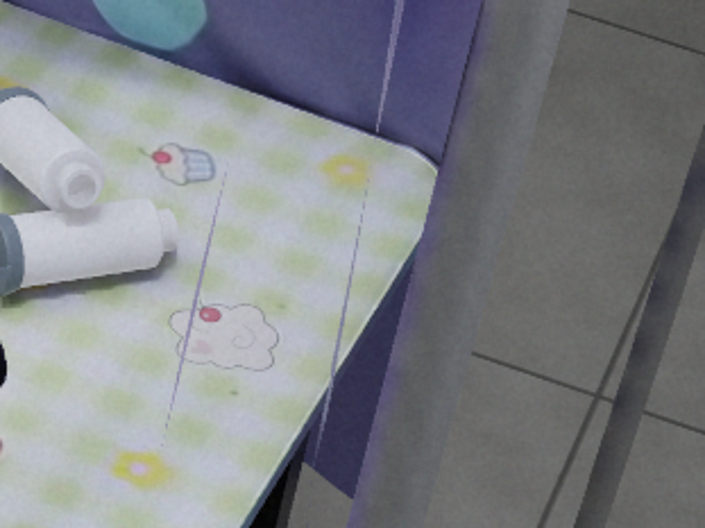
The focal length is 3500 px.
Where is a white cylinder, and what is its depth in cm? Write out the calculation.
Location: (23, 250)
Endpoints: (29, 213), (36, 285)
Size in the image = sqrt((36 - 29)^2 + (285 - 213)^2) = 72 px
Real size ≈ 4.4 cm
Depth = focal length * real size / size in the image = 3500 * 4.4 / 72 = 213.9 cm
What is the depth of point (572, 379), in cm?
334.4
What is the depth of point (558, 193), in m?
3.541
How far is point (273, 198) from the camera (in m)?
2.281
